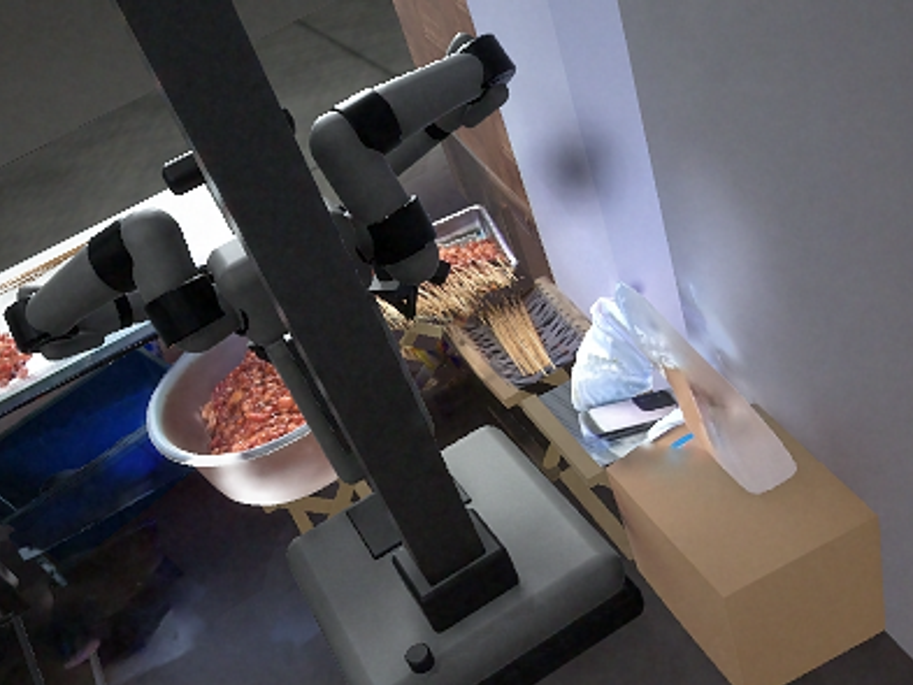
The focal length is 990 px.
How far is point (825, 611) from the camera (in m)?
1.454
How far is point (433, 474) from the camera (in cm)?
140.7
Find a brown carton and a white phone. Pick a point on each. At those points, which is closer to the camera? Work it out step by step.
Brown carton: at (807, 607), depth ≈ 143.0 cm
White phone: at (602, 416), depth ≈ 173.3 cm
Comparison: 143.0 < 173.3
Closer to the camera: brown carton
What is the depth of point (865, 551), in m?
1.406
